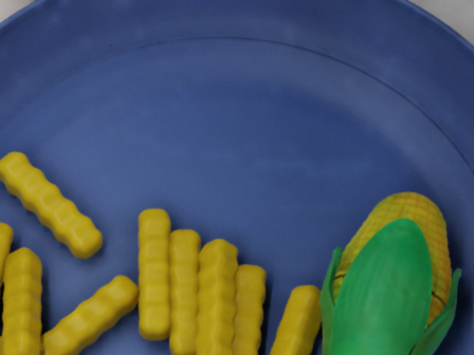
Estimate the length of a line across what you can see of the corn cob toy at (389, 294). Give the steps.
Real size: about 4.7 cm
Endpoints: (326, 276), (454, 314)
Size in the image = sqrt((454 - 326)^2 + (314 - 276)^2) = 134 px
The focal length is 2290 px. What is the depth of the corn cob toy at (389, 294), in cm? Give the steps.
Depth = focal length * real size / size in the image = 2290 * 4.7 / 134 = 80.3 cm
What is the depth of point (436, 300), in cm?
80.1
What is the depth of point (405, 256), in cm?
79.9
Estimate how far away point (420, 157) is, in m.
0.866
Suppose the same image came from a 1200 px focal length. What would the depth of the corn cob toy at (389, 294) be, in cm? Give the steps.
Depth = focal length * real size / size in the image = 1200 * 4.7 / 134 = 42.1 cm
